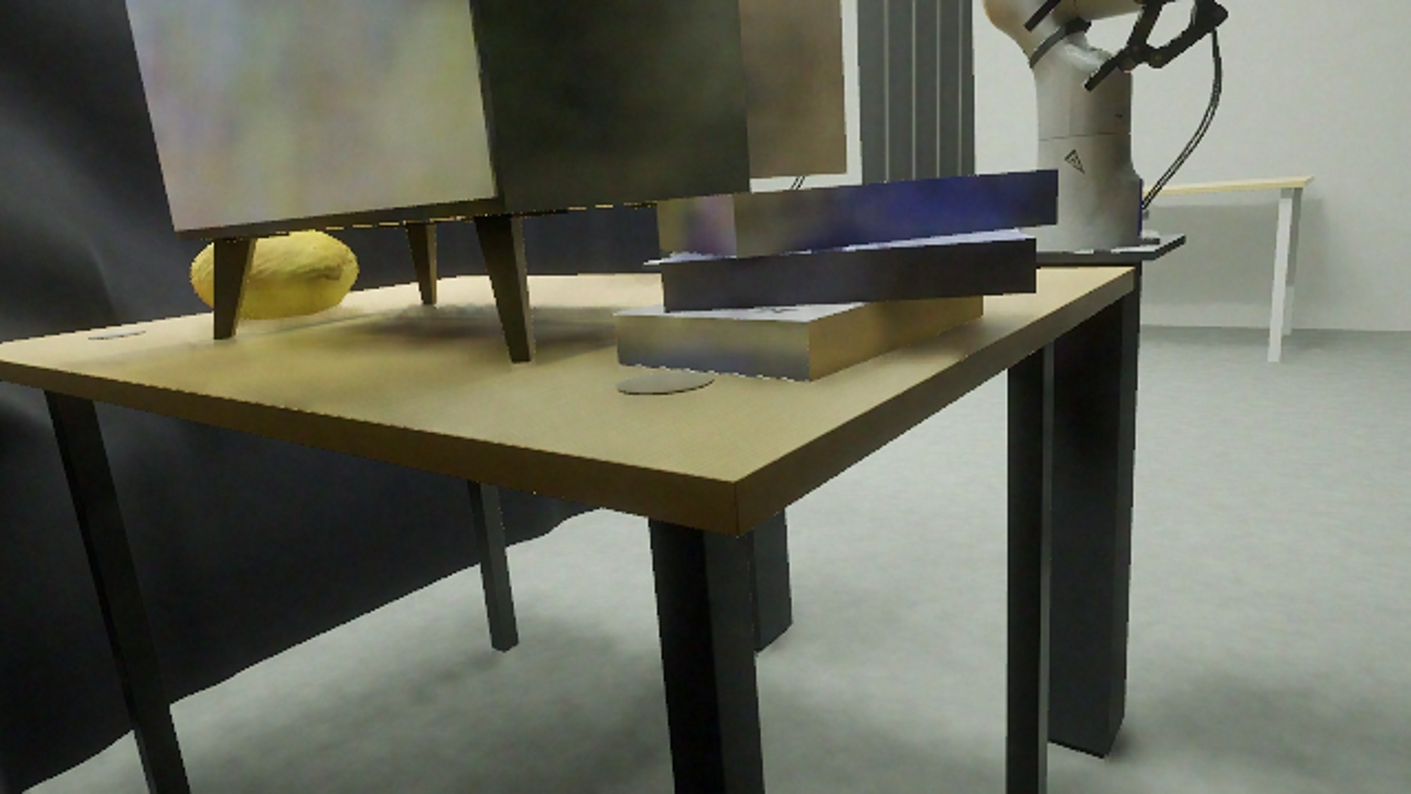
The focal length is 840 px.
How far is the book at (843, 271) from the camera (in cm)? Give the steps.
Actual size ~ 24.1 cm
Opposite edges: (661, 281), (1035, 261)
Size in pixels = sqrt((1035 - 661)**2 + (281 - 261)**2) = 375 px
Depth = focal length * actual size / size in pixels = 840 * 24.1 / 375 = 54.0 cm
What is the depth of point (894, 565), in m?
1.943
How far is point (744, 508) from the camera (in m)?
0.348
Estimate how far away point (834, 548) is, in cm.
206.4
